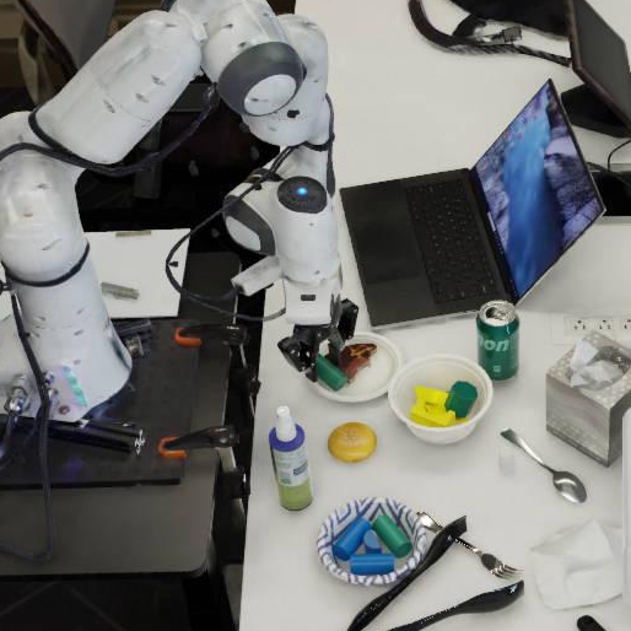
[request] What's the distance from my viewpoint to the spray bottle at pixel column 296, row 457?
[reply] 2.27 meters
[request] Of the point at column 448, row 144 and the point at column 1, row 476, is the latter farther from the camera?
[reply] no
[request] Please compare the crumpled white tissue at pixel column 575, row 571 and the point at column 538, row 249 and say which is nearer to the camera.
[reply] the crumpled white tissue at pixel column 575, row 571
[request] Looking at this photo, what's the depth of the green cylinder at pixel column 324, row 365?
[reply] 2.50 meters
